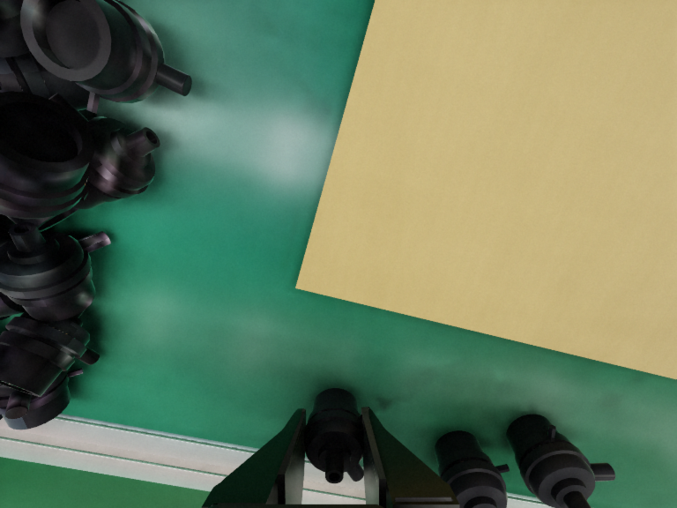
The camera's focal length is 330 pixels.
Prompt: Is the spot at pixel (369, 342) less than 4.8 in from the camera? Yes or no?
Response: No.

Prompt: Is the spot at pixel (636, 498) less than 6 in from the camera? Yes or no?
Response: No.

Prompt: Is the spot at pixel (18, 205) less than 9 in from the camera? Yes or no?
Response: Yes.

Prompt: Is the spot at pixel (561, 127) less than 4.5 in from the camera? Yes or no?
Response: No.

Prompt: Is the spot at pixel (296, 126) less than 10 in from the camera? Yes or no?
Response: Yes.

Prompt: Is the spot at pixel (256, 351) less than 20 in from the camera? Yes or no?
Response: Yes.

